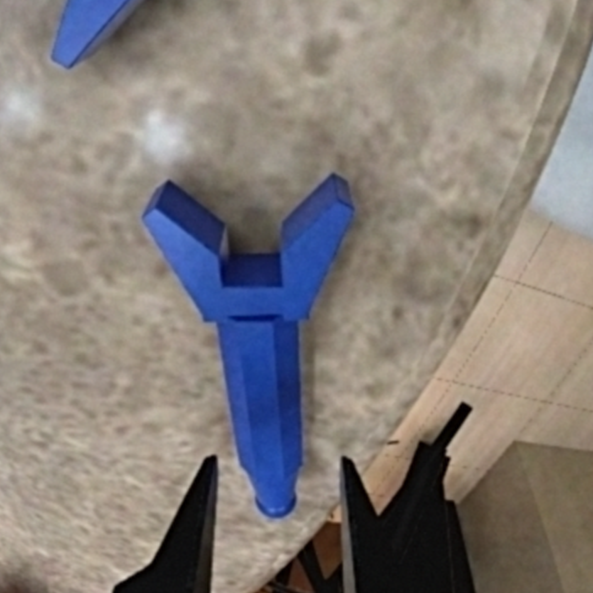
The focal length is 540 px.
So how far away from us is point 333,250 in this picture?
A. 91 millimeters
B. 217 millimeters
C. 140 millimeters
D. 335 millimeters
A. 91 millimeters

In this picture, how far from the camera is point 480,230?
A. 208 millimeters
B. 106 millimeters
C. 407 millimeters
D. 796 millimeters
B. 106 millimeters

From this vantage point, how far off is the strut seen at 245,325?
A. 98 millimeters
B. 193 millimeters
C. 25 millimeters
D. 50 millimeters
A. 98 millimeters

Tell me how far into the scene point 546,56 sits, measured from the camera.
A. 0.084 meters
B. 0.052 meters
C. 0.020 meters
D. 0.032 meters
A. 0.084 meters

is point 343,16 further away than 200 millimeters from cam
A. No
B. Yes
A. No

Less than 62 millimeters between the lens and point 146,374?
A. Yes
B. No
B. No

